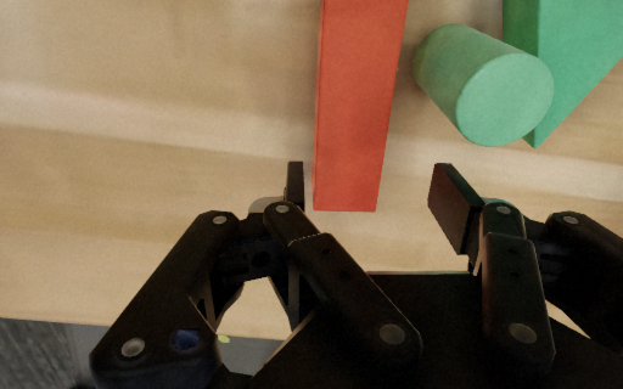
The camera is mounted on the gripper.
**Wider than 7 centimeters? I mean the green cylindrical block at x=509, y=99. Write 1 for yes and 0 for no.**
0

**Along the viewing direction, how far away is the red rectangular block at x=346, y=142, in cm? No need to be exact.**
20 centimeters

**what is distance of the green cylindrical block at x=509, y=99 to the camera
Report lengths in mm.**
154 millimeters

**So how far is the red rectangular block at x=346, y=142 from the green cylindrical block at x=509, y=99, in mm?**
77 millimeters

